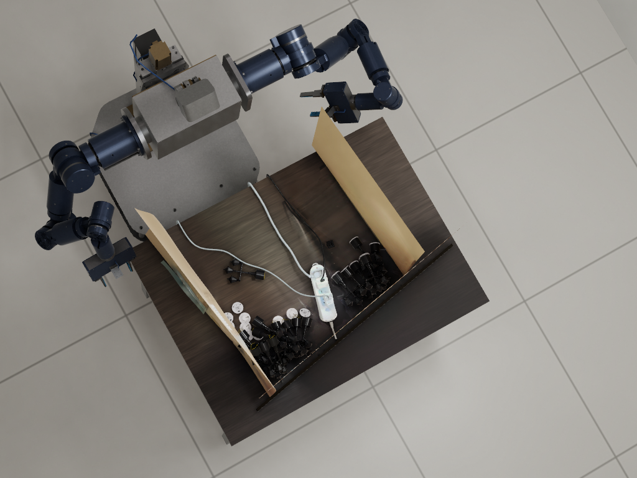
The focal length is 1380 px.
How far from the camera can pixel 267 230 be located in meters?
4.743

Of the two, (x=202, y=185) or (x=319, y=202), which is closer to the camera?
(x=319, y=202)

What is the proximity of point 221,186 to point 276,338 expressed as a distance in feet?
2.620

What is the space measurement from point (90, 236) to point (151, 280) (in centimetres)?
48.5

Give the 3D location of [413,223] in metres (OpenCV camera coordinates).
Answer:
(0.331, -0.053, 4.802)

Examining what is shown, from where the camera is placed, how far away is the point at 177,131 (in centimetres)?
417.6

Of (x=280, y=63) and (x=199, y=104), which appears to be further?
(x=280, y=63)

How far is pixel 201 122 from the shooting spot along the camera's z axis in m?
4.208

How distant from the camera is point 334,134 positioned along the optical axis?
4405mm

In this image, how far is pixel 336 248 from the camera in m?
4.756

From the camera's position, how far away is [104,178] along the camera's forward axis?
521.0 centimetres

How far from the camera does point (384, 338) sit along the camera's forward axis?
4712 millimetres

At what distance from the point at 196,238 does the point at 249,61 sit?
71.4cm

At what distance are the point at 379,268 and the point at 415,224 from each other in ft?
0.670

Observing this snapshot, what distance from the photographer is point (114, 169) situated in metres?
5.076

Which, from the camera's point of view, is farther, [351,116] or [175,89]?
[351,116]

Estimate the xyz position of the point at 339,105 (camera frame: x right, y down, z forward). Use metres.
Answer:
(0.069, -0.445, 4.588)

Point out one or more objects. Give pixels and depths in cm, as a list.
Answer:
- black lamp (364, 259): 467.9 cm
- plain cardboard side wall (395, 226): 442.7 cm
- white power strip (328, 316): 467.9 cm
- printed cardboard side wall (162, 237): 432.1 cm
